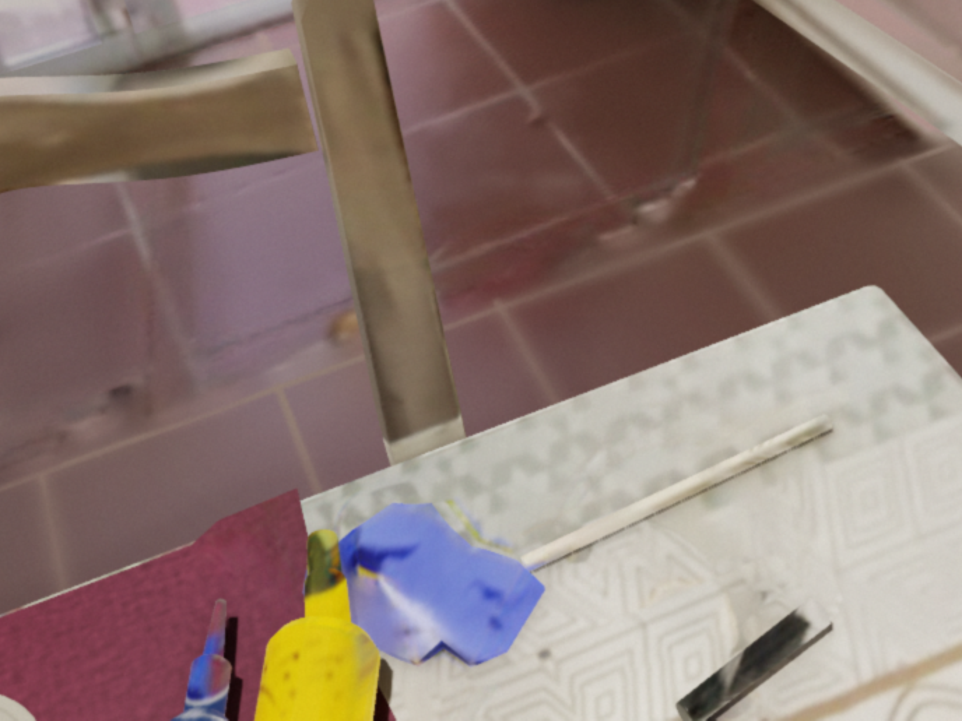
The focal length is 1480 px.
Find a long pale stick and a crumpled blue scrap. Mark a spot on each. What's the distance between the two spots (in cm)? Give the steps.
Long pale stick: pixel (684, 488), depth ≈ 89.0 cm
Crumpled blue scrap: pixel (407, 581), depth ≈ 84.8 cm
Offset across the image ≈ 17.0 cm
Depth offset = 89.0 − 84.8 = 4.2 cm
Total distance = √(offset across the image² + depth offset²) = √(17.0² + 4.2²) = 17.5 cm
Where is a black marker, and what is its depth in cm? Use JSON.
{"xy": [726, 678], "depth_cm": 78.4}
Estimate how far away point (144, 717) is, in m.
0.824
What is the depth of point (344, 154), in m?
0.888
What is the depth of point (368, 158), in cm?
89.4
